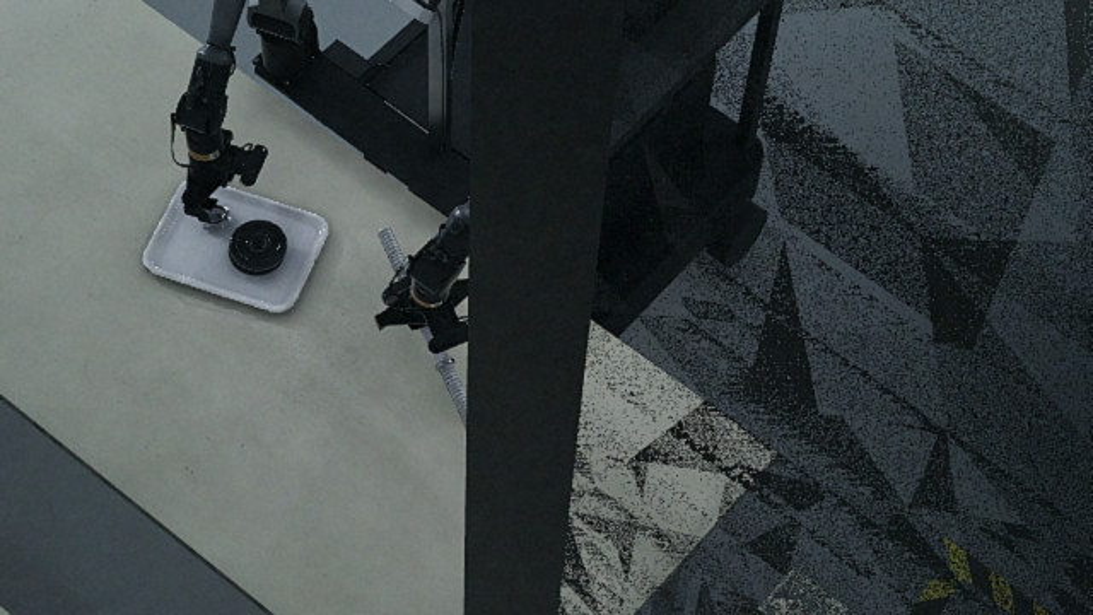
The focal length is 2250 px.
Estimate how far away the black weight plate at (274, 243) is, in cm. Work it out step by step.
Physical size ≈ 9.3 cm
Opposite edges: (228, 245), (286, 245)
Apparent size = 286 − 228 = 58 px
Depth = focal length × physical size ÷ apparent size = 2250 × 9.3 ÷ 58 = 360.8 cm
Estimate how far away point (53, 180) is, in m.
3.735
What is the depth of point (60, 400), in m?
3.523
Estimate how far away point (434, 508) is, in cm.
345.3
